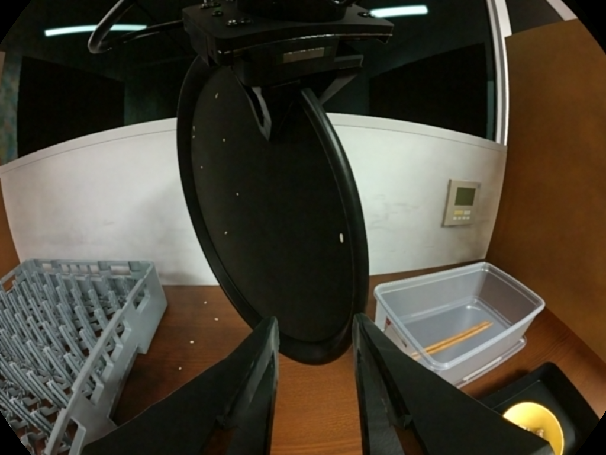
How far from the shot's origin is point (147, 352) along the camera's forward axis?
0.328 meters

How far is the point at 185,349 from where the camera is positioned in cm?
35.4

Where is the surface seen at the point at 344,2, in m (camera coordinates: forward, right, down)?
(0.054, 0.013, -0.072)

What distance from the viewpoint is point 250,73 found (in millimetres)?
86

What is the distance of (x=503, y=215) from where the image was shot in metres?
0.586

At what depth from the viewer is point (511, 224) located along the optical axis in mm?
550

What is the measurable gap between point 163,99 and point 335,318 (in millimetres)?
550

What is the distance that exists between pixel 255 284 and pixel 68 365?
1.250 feet

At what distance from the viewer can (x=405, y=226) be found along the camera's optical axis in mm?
572

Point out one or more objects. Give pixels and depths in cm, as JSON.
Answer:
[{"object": "grey dishwasher rack", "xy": [142, 281], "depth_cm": 36.8}]

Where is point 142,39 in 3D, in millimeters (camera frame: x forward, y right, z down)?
(364, -376, -440)

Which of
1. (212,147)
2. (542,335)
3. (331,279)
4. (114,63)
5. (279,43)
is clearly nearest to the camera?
(279,43)

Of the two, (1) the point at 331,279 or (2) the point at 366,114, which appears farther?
(2) the point at 366,114

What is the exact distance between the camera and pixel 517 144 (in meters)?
0.496

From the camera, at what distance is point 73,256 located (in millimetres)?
461

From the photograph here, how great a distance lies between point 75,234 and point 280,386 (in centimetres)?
62.1

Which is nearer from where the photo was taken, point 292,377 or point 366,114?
point 292,377

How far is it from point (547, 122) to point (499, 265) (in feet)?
1.508
